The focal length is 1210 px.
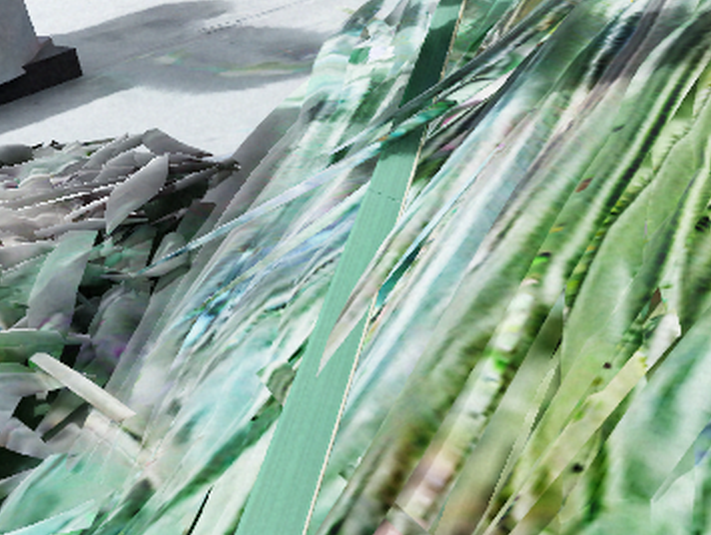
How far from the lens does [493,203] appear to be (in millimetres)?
493

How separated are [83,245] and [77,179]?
0.121 m

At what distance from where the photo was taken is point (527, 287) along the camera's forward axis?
41.5 centimetres

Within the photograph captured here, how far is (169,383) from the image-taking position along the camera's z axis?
46.1 centimetres

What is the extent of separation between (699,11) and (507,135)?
0.170 m

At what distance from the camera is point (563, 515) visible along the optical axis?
326mm

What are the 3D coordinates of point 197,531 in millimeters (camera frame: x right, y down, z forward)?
(-48, 81, 364)

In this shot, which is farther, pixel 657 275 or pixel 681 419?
pixel 657 275

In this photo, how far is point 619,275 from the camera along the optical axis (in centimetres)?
42.8

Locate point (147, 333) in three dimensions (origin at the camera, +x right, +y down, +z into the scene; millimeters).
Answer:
(-88, 28, 509)

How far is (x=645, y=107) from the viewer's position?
21.27 inches

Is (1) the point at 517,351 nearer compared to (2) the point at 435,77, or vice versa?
(1) the point at 517,351

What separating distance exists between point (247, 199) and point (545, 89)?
6.27 inches

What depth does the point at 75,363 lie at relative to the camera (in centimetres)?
49.3

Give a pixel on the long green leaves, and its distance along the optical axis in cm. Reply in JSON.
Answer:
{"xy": [435, 53], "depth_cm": 73.8}

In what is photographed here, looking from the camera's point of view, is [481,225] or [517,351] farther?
[481,225]

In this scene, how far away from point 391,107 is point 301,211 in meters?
0.136

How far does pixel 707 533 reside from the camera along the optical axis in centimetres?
31.2
